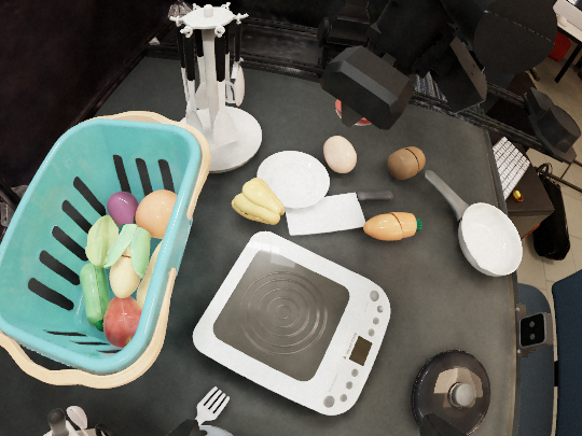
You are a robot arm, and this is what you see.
| range to the teal basket seen at (180, 148) (m) | 0.313 |
| the spot at pixel (498, 20) z-depth (m) | 0.118 |
| camera range to the white fork seen at (201, 417) (m) | 0.280 |
| the spot at pixel (527, 362) to the white square slab seen at (304, 301) dist (m) | 0.701 |
